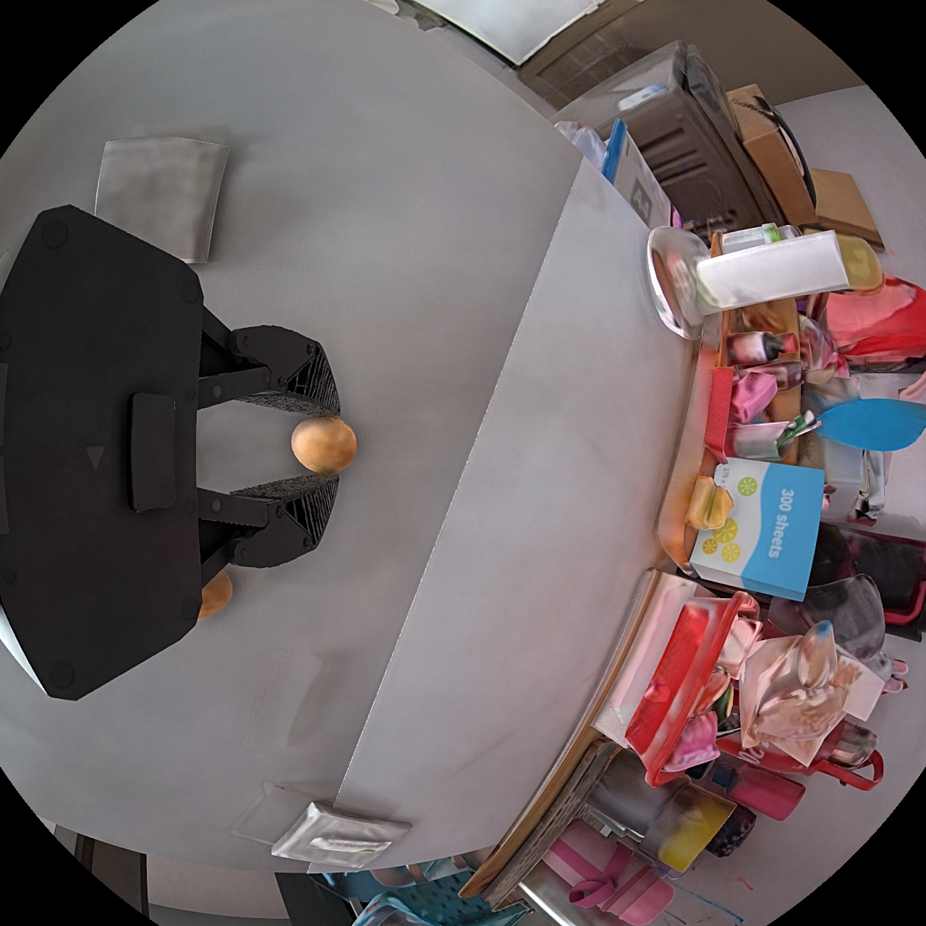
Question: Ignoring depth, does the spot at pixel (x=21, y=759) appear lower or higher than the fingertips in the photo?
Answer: Lower.

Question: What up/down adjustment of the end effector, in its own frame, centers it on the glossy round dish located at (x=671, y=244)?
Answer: 23.8 cm up.

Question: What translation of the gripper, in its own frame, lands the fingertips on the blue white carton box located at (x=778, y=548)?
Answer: 37.4 cm right, then 9.9 cm down, then 12.4 cm forward.

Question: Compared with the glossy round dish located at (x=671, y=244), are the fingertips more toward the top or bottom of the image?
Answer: Bottom.

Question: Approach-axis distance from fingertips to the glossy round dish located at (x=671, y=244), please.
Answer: About 19.8 cm.

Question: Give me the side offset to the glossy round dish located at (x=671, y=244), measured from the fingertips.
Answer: 29.4 cm right.

